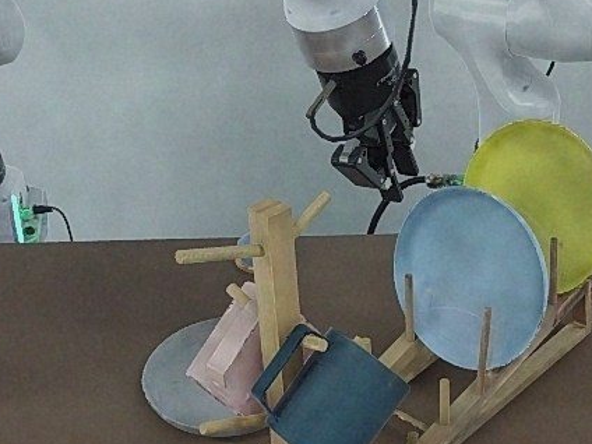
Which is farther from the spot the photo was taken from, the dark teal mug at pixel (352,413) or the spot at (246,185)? spot at (246,185)
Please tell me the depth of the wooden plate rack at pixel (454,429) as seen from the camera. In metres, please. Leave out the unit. 1.13
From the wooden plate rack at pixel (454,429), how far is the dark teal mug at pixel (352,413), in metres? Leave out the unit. 0.23
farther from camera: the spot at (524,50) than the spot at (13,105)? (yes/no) no
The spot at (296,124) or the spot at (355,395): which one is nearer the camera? spot at (355,395)
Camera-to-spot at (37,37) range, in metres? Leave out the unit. 1.95
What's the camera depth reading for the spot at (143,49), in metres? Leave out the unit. 1.95
